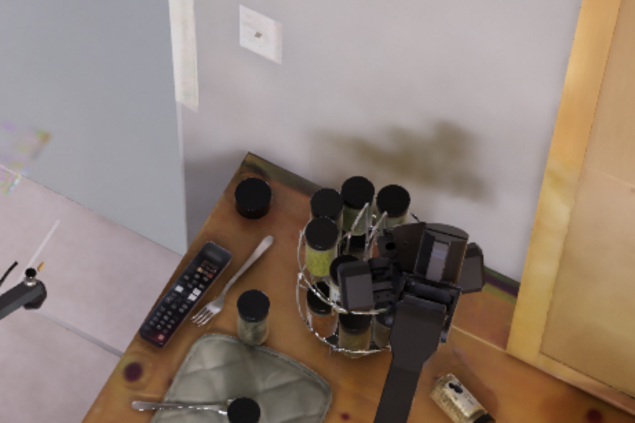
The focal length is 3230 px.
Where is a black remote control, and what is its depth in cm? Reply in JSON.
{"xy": [211, 269], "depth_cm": 445.5}
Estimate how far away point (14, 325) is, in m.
5.427
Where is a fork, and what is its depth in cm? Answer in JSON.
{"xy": [216, 307], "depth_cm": 444.9}
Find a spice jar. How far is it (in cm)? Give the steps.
Pixel: (453, 400)
Edge pixels: (438, 381), (473, 420)
Span in the image = √((473 - 438)² + (420 - 381)²) = 52 px
True span ≈ 7.3 cm
Distance from the camera = focal length · true span / span in the image = 3230 · 7.3 / 52 = 453.4 cm
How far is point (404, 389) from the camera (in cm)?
395.0
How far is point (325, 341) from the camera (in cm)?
437.5
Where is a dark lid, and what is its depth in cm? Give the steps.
Pixel: (259, 201)
Edge pixels: (252, 178), (252, 219)
Span in the image = 219 - 178 = 41 px
True span ≈ 5.8 cm
Distance from the camera = focal length · true span / span in the image = 3230 · 5.8 / 41 = 456.9 cm
